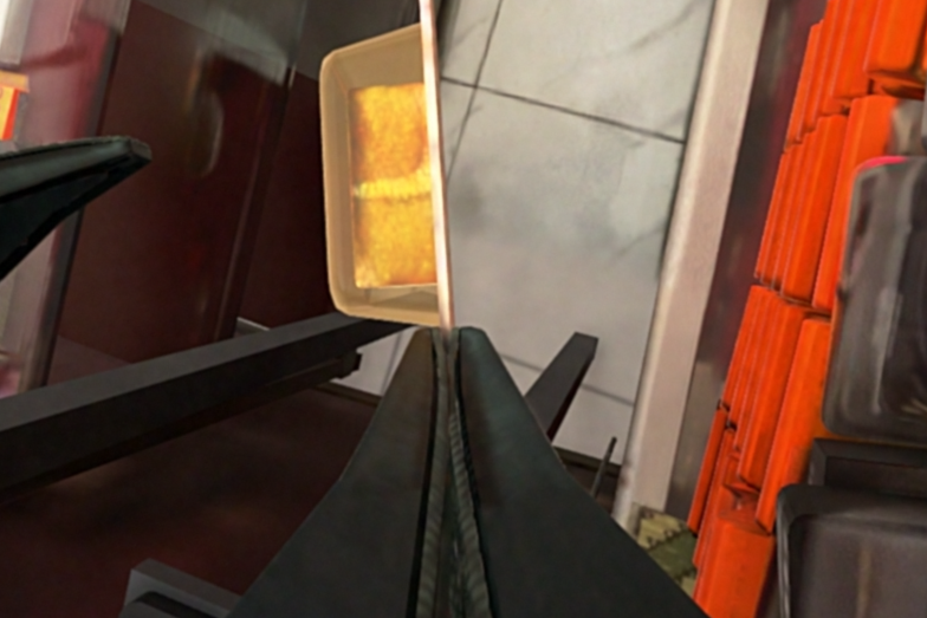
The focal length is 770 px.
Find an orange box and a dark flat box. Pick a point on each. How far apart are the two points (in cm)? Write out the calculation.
Orange box: pixel (819, 153), depth ≈ 27.7 cm
Dark flat box: pixel (872, 473), depth ≈ 20.5 cm
Difference across the image ≈ 9.4 cm
Depth difference = 27.7 - 20.5 = 7.2 cm
Distance = √(difference across the image² + depth difference²) = √(9.4² + 7.2²) = 11.8 cm
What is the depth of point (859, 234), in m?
0.223
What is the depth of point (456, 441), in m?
0.070
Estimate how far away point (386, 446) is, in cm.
6.9
